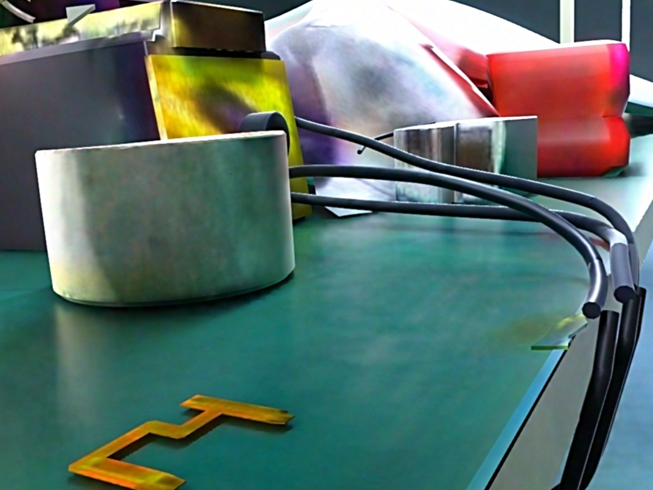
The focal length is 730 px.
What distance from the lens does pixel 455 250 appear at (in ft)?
0.960

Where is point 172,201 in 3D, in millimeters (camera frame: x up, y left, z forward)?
(13, 46, 220)

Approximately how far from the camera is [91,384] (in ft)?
0.530

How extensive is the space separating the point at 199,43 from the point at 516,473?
25.4 centimetres

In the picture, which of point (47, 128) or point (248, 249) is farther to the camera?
point (47, 128)

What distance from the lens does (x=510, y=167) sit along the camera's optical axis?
430 mm

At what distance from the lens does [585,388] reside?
0.203 metres

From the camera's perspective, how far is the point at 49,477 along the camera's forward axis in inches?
4.66

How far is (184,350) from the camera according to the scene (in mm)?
183

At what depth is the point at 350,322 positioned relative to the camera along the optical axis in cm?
19.9

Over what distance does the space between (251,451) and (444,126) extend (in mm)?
328

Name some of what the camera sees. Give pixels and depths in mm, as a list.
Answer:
- yellow component [150,477]: 113 mm
- dark grey cord [382,148]: 364 mm
- red packet [588,72]: 521 mm
- black power cords [559,223]: 237 mm

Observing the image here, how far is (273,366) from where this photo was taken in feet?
0.548

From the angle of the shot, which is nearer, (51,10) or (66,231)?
(66,231)

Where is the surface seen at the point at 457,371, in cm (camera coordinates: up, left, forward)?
(-2.7, -2.8, 15.8)

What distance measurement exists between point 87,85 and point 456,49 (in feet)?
0.955

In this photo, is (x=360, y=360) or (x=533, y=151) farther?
(x=533, y=151)

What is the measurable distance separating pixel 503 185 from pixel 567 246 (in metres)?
0.046
